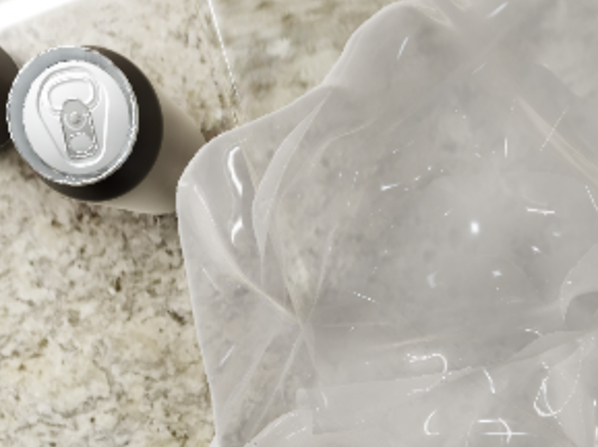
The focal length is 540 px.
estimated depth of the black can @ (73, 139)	23cm
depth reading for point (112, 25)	36cm
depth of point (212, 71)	35cm
